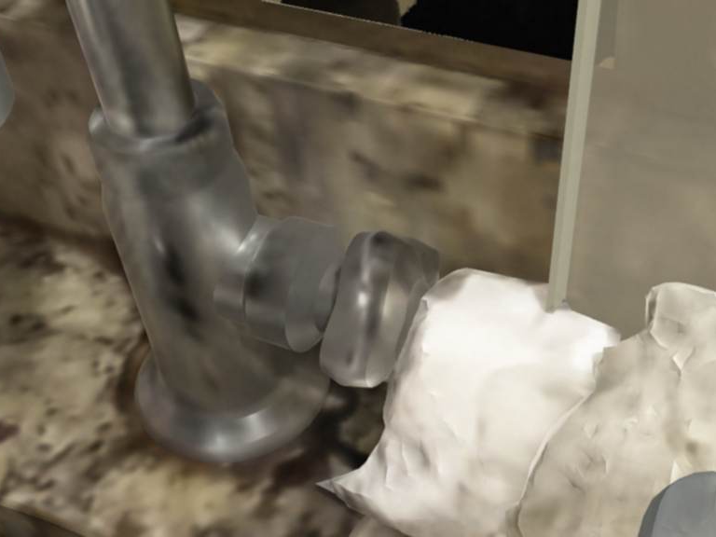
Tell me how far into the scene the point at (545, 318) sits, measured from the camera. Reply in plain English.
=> The point at (545, 318) sits about 0.227m away.
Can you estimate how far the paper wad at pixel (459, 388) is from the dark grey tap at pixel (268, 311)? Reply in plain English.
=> Somewhere around 0.049m.
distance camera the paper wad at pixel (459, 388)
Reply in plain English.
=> 0.204m or so.
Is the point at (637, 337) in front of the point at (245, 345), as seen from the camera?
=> yep
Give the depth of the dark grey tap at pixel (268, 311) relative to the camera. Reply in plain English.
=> 0.231m or so.
